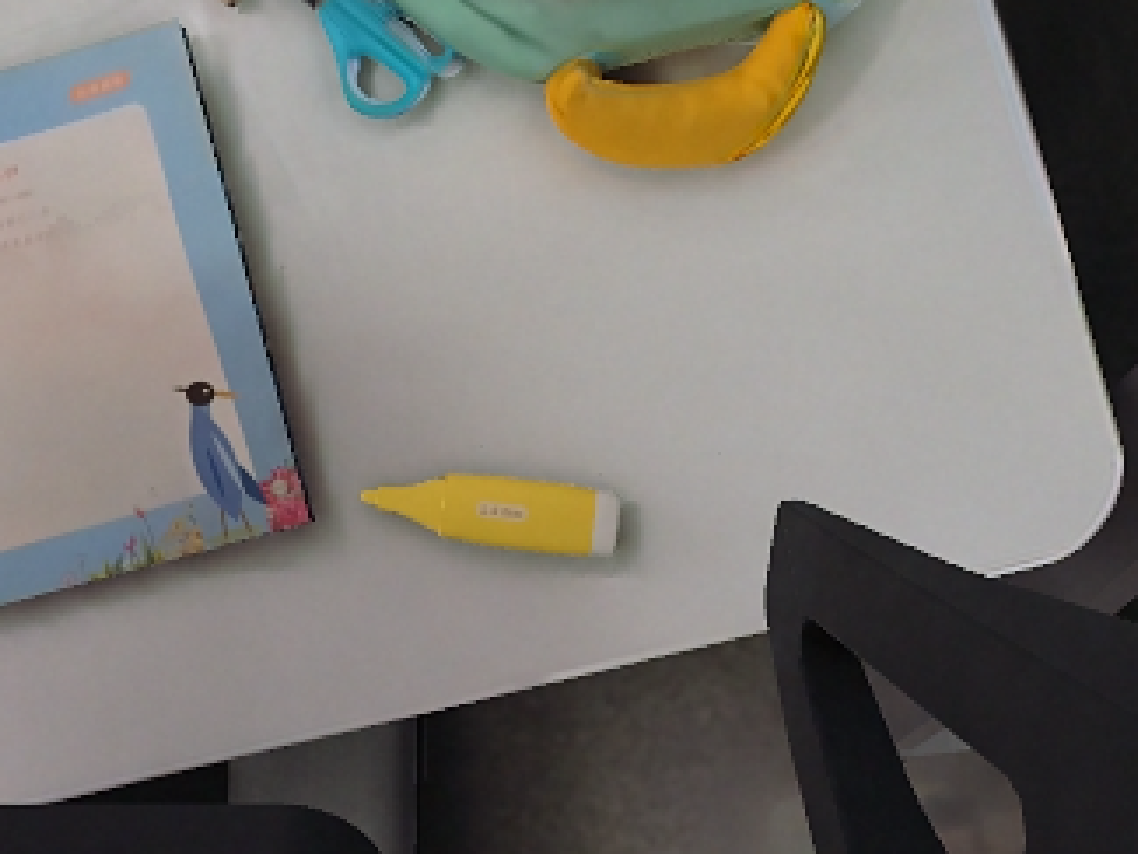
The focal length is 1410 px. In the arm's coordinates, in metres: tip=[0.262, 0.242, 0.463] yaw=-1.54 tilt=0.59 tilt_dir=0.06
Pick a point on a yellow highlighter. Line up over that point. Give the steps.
Yellow highlighter: pixel (547, 509)
Going straight down, the gripper lands at: (421, 546)
Gap right in the image ≈ 0.049 m
Gap up in the image ≈ 0.014 m
Image right, in the arm's axes = (cos(yaw), sin(yaw)) = (cos(-1.54), sin(-1.54)) = (0.031, -1.000)
Image up, in the arm's axes = (-sin(yaw), cos(yaw)) = (1.000, 0.031)
Move = gap right · image right + gap up · image up = 0.049 · (0.031, -1.000) + 0.014 · (1.000, 0.031) = (0.016, -0.049) m
Goal = tip + move = (0.262, 0.242) + (0.016, -0.049) = (0.278, 0.193) m
Distance to move = √(0.016² + (-0.049)²) = 0.052 m
Lined up already (within 0.02 m)? 0.052 ≥ 0.02, so no
